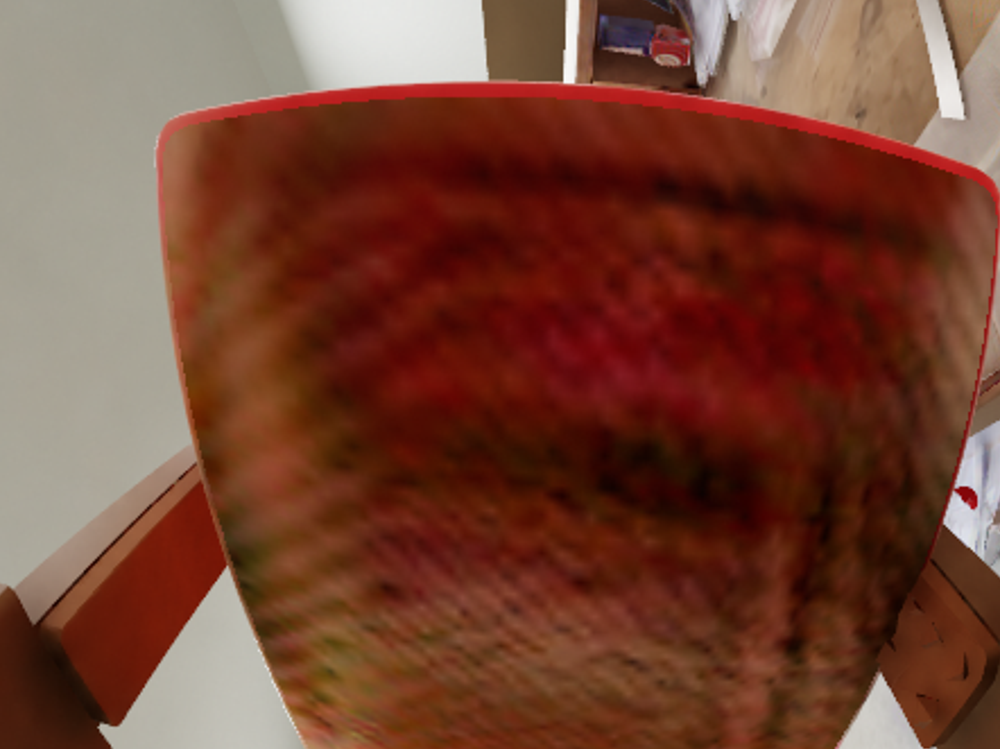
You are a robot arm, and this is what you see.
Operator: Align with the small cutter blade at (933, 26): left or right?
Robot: Right
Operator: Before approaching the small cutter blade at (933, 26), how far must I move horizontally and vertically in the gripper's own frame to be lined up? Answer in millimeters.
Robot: Right: 197 millimeters, up: 148 millimeters
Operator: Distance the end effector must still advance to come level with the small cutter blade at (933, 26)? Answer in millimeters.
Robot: 184 millimeters
